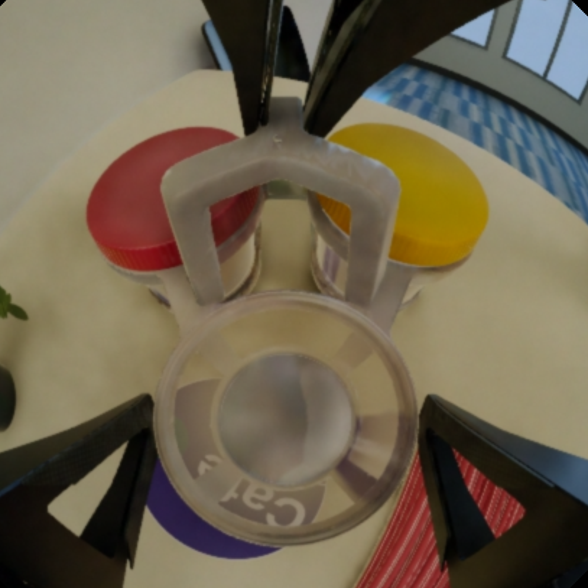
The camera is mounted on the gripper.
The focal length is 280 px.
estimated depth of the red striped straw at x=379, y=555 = 11 cm
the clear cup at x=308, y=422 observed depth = 14 cm
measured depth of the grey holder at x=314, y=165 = 6 cm
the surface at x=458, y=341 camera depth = 18 cm
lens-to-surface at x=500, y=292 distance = 19 cm
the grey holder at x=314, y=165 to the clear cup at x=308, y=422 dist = 13 cm
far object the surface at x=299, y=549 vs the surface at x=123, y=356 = the surface at x=123, y=356
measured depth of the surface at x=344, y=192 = 7 cm
